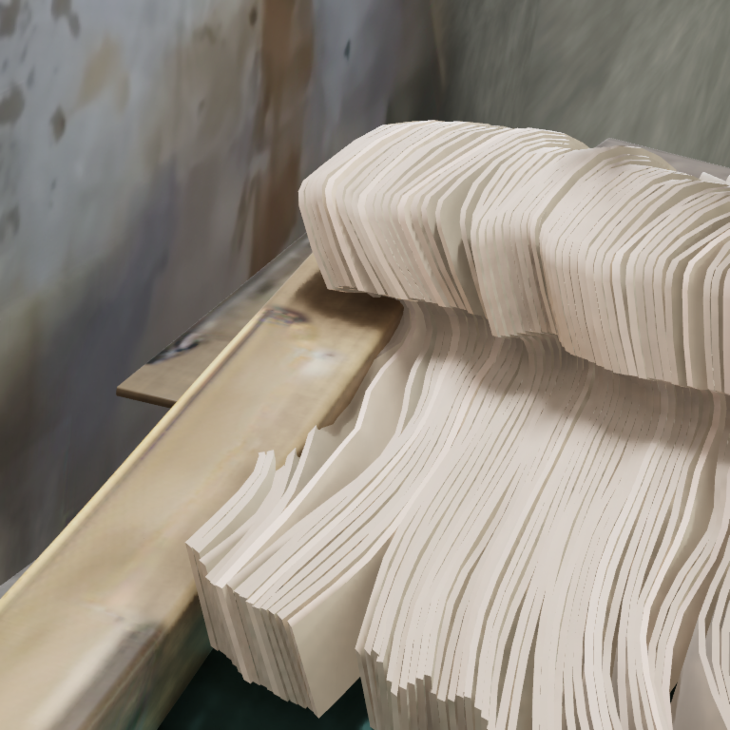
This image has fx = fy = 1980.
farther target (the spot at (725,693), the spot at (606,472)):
the spot at (606,472)
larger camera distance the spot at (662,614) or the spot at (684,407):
the spot at (684,407)
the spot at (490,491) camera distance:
45.1 cm
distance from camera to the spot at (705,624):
42.5 cm
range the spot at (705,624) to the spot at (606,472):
5.8 cm
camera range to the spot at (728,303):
47.9 cm
